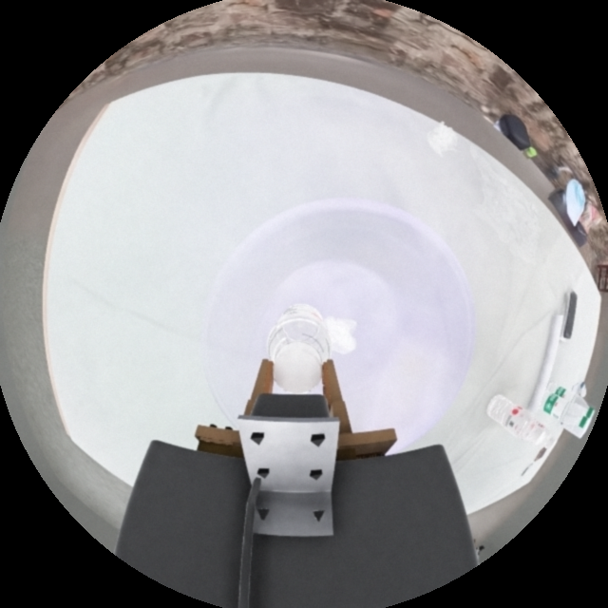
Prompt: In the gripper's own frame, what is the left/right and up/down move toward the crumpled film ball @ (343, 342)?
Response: right: 0.058 m / down: 0.086 m

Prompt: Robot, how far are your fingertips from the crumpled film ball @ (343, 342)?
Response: 0.160 m

